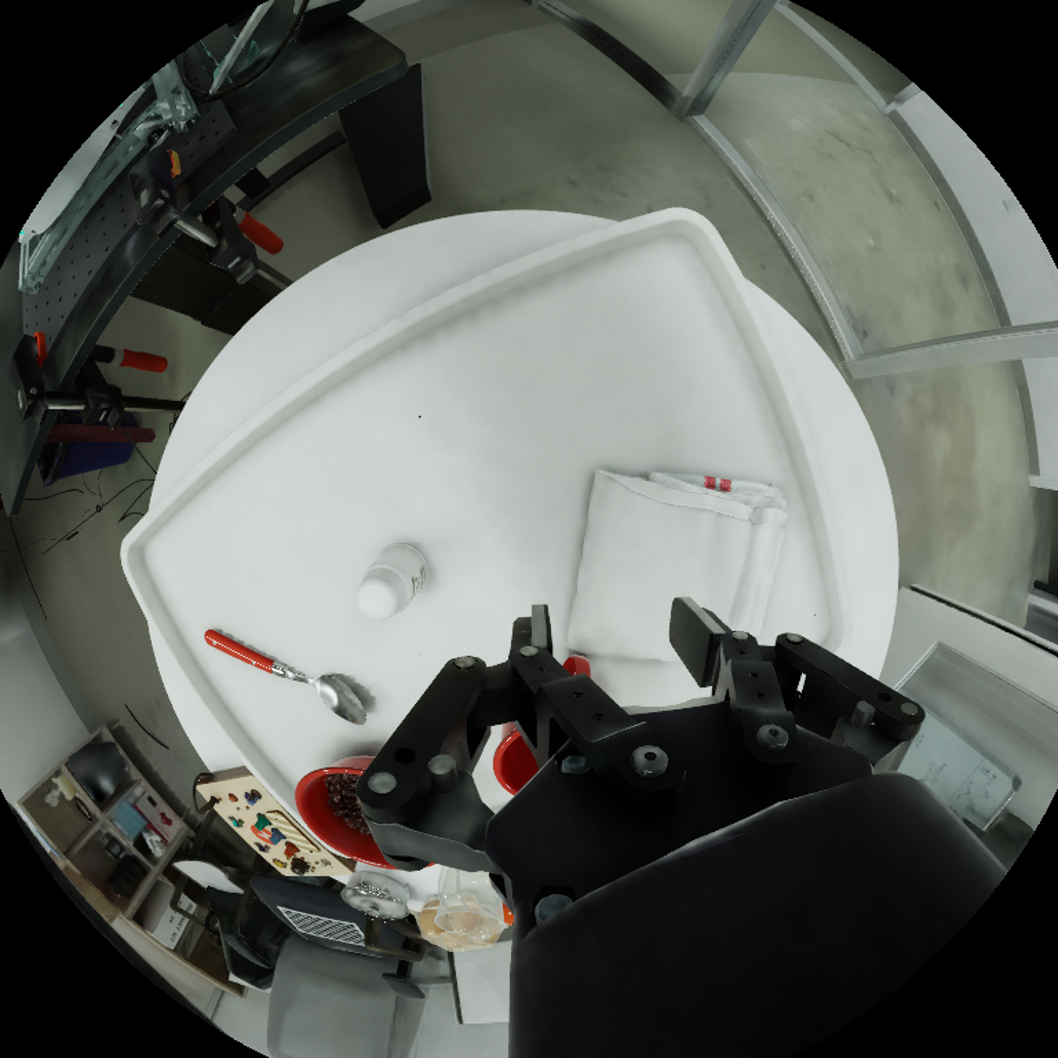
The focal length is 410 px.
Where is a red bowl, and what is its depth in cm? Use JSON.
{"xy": [306, 795], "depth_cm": 29.7}
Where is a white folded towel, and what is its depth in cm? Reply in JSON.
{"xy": [633, 517], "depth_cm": 29.8}
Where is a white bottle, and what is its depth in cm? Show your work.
Location: (390, 573)
Endpoints: (371, 564), (411, 600)
Size in the image = √((411 − 371)² + (600 − 564)²) = 54 px
Actual size ≈ 3.6 cm
Depth = focal length × actual size / size in the image = 410 × 3.6 / 54 = 27.3 cm
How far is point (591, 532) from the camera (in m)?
0.30
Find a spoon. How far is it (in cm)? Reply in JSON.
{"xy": [328, 693], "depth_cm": 32.5}
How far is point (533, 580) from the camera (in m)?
0.31
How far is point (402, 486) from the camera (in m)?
0.30
